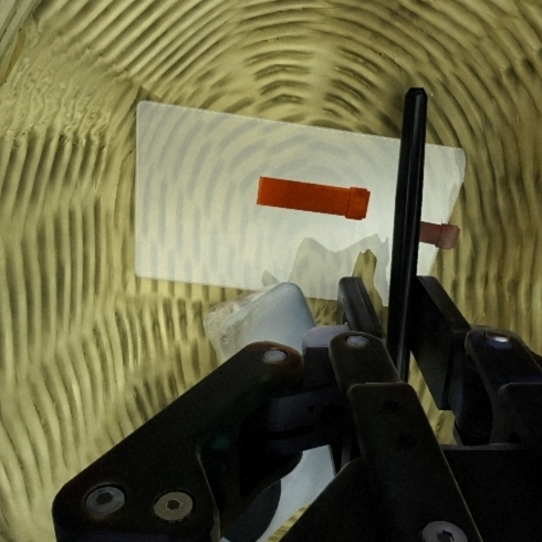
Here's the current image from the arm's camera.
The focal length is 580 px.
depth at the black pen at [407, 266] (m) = 0.159
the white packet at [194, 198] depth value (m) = 0.158
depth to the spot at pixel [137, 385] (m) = 0.183
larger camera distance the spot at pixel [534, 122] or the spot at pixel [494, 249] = spot at pixel [494, 249]
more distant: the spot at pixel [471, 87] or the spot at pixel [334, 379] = spot at pixel [471, 87]
